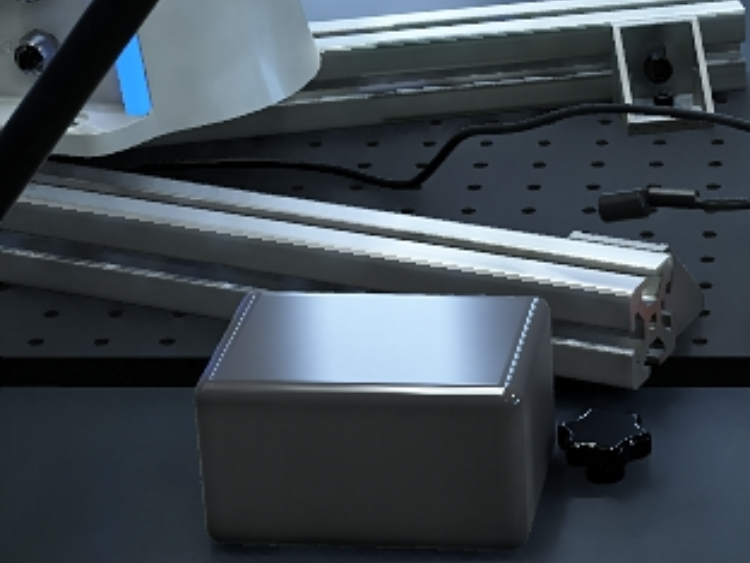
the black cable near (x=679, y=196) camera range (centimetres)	103.0
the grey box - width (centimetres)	12.7
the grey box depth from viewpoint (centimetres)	100.8
